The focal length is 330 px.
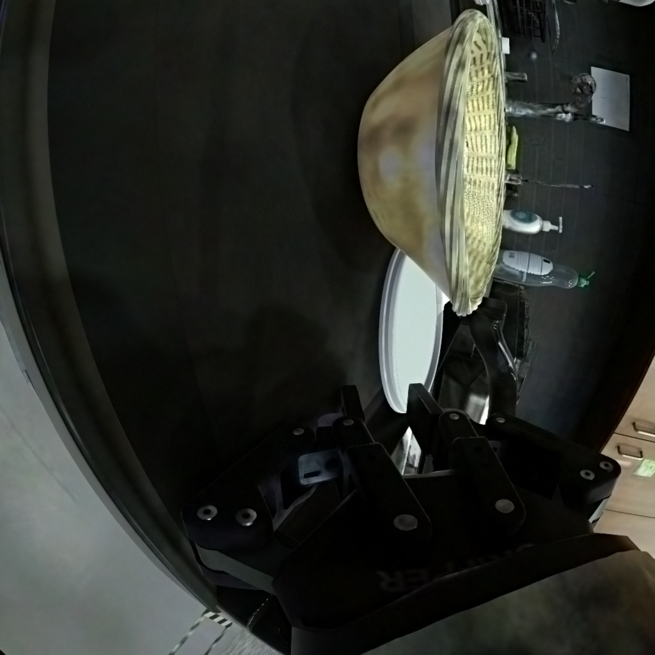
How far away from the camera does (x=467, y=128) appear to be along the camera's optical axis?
0.751 feet

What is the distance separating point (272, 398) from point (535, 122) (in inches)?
42.03

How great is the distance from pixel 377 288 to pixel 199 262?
4.76 inches

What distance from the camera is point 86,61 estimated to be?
1.45 inches

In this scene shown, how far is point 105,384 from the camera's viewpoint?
60 millimetres

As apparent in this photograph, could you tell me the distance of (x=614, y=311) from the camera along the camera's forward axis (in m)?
0.825

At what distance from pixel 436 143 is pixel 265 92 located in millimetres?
51

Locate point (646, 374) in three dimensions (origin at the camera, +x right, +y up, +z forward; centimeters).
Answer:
(85.7, -12.6, 60.0)

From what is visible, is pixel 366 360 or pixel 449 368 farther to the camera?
pixel 449 368

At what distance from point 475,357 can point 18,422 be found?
1054mm

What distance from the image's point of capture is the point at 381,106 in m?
0.105

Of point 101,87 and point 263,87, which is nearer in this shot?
point 101,87

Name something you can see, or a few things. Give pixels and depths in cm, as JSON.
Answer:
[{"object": "clear dish soap bottle", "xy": [529, 264], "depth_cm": 61.9}, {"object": "white soap pump bottle", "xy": [520, 225], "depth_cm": 71.3}, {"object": "black dish rack", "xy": [510, 17], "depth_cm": 46.5}, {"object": "woven basket", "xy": [420, 142], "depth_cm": 8.7}]

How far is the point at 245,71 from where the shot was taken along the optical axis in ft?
0.231

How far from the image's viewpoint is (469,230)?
24.1 centimetres

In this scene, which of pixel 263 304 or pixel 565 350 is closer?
pixel 263 304

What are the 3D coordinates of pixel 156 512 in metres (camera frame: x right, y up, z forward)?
(-0.046, -0.050, 0.072)

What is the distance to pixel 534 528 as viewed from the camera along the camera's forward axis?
2.41 inches
